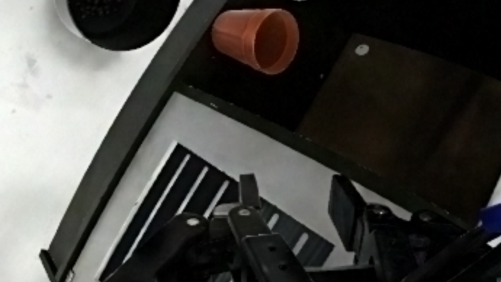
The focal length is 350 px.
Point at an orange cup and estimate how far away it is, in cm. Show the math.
Location: (263, 39)
Edge pixels: (213, 41), (299, 41)
Apparent span = 299 - 213 = 86 px
Physical span ≈ 10.2 cm
Distance from the camera = focal length * physical span / apparent span = 350 * 10.2 / 86 = 41.5 cm
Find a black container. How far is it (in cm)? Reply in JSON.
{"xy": [141, 9], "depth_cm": 38.5}
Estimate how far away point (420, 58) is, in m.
0.505
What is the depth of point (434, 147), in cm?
45.4
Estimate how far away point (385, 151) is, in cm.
49.8
